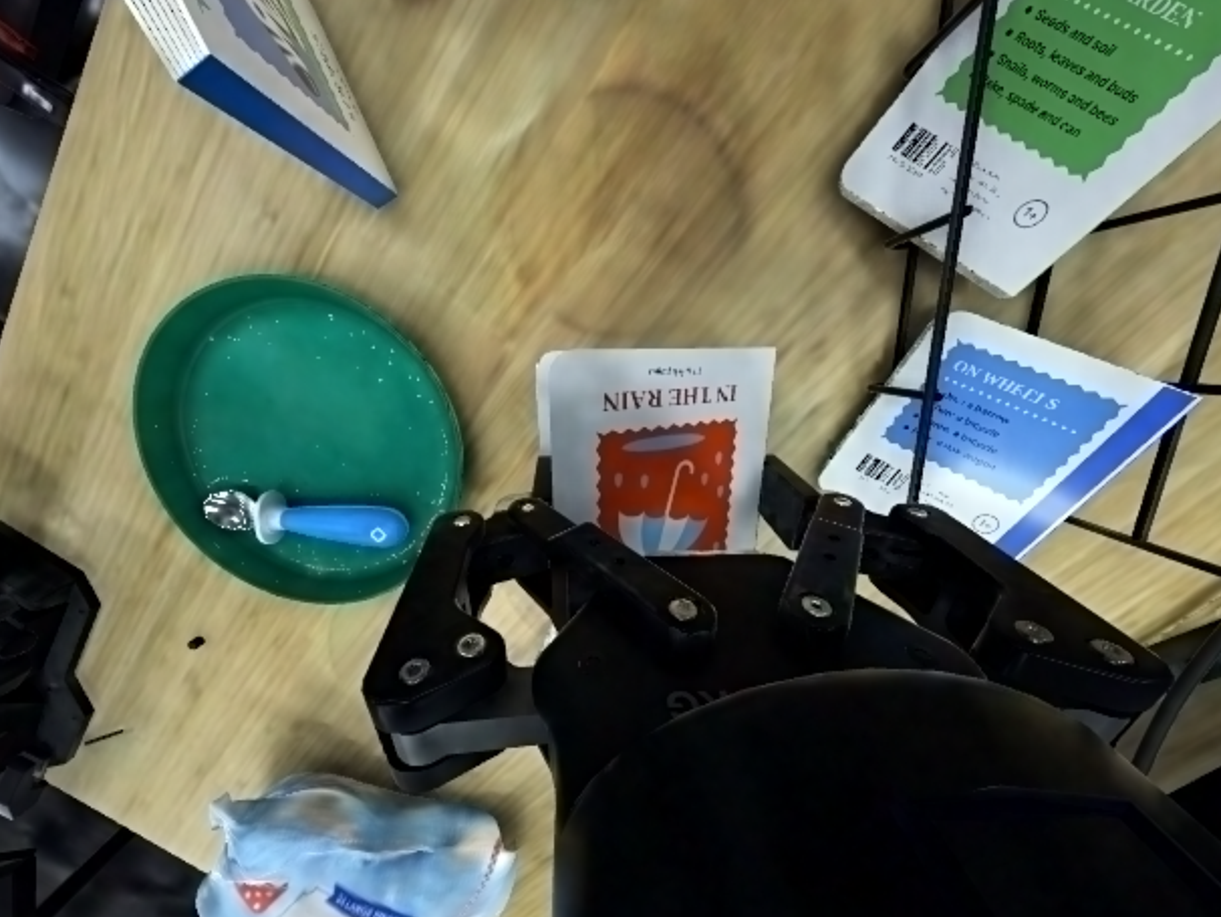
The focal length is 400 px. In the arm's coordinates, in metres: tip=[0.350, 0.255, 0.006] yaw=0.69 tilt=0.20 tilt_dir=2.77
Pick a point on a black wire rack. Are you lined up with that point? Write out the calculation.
Black wire rack: at (982, 53)
Going straight down, the gripper lands at: (640, 439)
Gap right in the image ≈ 0.103 m
Gap up in the image ≈ 0.141 m
Image right, in the arm's axes = (cos(yaw), sin(yaw)) = (cos(0.69), sin(0.69)) = (0.771, 0.637)
Image up, in the arm's axes = (-sin(yaw), cos(yaw)) = (-0.637, 0.771)
Move = gap right × image right + gap up × image up = 0.103 × (0.771, 0.637) + 0.141 × (-0.637, 0.771) = (-0.010, 0.174) m
New position = tip + move = (0.350, 0.255) + (-0.010, 0.174) = (0.340, 0.429) m
Length of the move = √((-0.010)² + 0.174²) = 0.174 m
Lined up (within 0.02 m)? 0.174 ≥ 0.02, so no
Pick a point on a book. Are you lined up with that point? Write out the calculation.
Book: at (297, 107)
Going straight down, the gripper lands at: (640, 439)
Gap right in the image ≈ -0.128 m
Gap up in the image ≈ 0.130 m
Image right, in the arm's axes = (cos(yaw), sin(yaw)) = (cos(0.69), sin(0.69)) = (0.771, 0.637)
Image up, in the arm's axes = (-sin(yaw), cos(yaw)) = (-0.637, 0.771)
Move = gap right × image right + gap up × image up = -0.128 × (0.771, 0.637) + 0.130 × (-0.637, 0.771) = (-0.181, 0.019) m
New position = tip + move = (0.350, 0.255) + (-0.181, 0.019) = (0.169, 0.274) m
Length of the move = √((-0.181)² + 0.019²) = 0.182 m
Lined up (within 0.02 m)? 0.182 ≥ 0.02, so no
